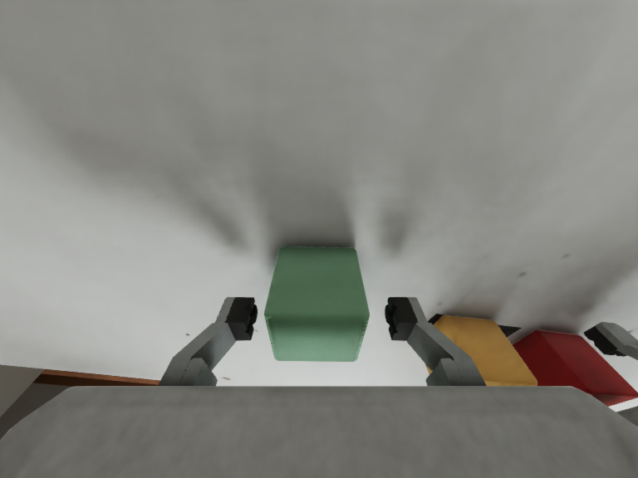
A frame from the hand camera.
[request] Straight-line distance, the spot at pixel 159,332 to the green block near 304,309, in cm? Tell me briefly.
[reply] Approximately 17.7 centimetres.
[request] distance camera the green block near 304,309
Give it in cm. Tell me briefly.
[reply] 9.5 centimetres, roughly.
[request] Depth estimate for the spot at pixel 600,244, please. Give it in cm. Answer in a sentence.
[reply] That's 12.9 centimetres.
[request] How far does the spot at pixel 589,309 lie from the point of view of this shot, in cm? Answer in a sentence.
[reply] It's roughly 17.0 centimetres from the lens.
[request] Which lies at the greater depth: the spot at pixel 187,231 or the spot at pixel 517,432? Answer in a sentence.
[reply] It's the spot at pixel 187,231.
